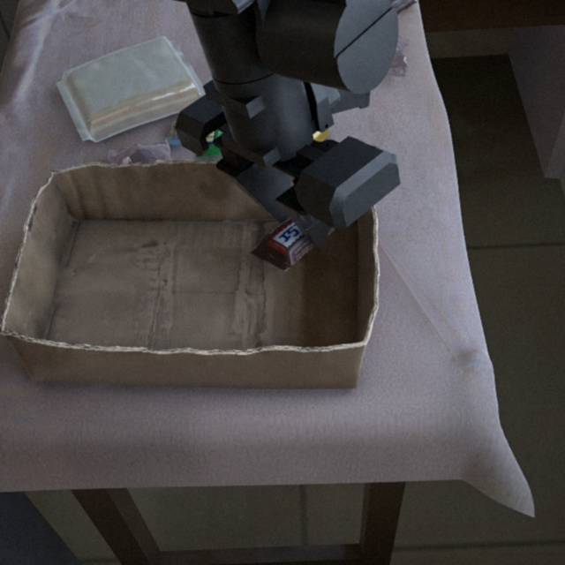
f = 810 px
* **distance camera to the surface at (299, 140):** 54.9 centimetres
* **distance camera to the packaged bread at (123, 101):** 75.4 centimetres
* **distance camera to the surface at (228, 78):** 51.1 centimetres
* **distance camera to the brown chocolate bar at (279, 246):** 61.0 centimetres
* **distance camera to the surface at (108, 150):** 76.3 centimetres
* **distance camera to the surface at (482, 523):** 125.9 centimetres
